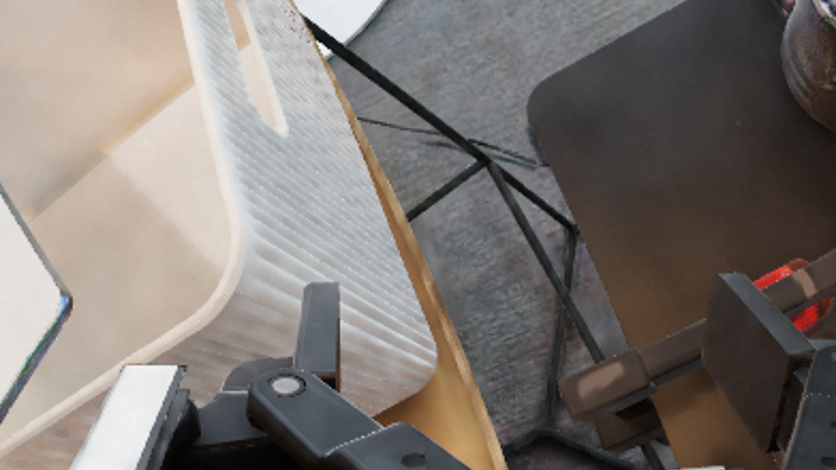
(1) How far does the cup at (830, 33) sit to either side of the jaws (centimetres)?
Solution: right 13.3
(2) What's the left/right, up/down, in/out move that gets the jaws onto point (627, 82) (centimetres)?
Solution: right 8.7, up 1.2, forward 20.7
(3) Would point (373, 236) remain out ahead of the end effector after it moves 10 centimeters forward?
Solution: yes
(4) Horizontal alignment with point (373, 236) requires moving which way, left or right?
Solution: left
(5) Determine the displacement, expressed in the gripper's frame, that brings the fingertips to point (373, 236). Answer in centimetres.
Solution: left 3.3, down 5.7, forward 18.5
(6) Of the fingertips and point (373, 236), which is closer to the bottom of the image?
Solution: the fingertips
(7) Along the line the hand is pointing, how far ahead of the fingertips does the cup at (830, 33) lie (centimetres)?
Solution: 10.4
